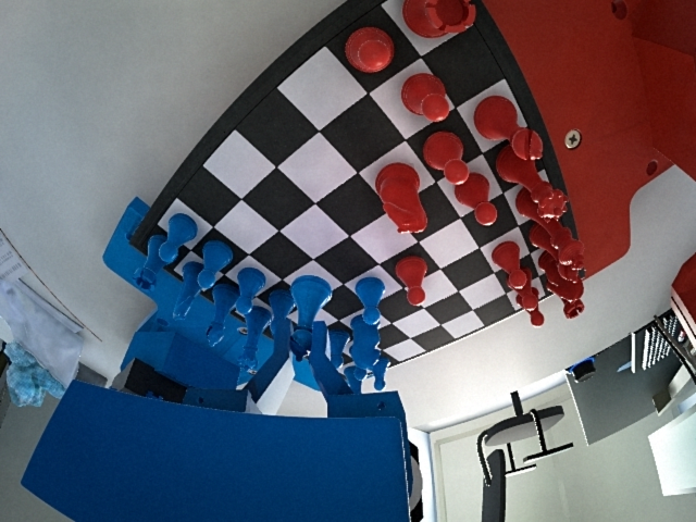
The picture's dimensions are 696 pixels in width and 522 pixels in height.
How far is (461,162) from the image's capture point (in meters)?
0.089

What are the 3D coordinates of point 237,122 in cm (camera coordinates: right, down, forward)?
(-3.9, -4.9, 9.9)

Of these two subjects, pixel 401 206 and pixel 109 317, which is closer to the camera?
pixel 401 206

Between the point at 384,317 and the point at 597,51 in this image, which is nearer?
the point at 597,51

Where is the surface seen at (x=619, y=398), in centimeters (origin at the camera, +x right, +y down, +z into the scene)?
(62.2, 31.5, 47.6)

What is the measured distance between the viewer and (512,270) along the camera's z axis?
127 mm

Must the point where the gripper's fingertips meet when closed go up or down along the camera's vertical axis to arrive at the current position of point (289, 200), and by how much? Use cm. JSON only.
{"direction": "up", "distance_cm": 4.8}

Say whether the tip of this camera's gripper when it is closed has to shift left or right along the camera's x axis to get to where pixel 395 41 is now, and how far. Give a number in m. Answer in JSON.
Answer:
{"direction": "right", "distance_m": 0.020}

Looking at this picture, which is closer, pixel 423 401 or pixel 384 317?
pixel 384 317

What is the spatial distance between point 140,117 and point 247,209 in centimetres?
6.8

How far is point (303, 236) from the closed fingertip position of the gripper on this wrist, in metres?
0.042

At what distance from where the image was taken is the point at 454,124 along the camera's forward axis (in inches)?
3.92

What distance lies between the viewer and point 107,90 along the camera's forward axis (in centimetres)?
9.7

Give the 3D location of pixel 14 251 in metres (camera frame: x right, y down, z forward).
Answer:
(-0.294, -0.008, 0.163)

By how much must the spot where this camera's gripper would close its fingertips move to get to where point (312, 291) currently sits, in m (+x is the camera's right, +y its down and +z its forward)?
(-0.008, -0.012, 0.003)

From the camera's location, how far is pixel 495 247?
137 millimetres

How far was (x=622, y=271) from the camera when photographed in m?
0.174

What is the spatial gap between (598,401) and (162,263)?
2.452 ft

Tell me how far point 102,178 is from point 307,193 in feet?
0.385

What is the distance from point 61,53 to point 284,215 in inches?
5.60

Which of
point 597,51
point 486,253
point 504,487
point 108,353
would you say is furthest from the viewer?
point 504,487

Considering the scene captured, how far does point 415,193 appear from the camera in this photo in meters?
0.106

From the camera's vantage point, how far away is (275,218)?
0.128 m

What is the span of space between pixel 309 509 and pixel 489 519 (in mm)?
1892

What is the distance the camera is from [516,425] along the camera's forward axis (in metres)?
1.308

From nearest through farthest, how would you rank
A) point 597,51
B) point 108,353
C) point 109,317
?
point 597,51 → point 109,317 → point 108,353

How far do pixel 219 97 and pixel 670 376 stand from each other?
1.032 meters
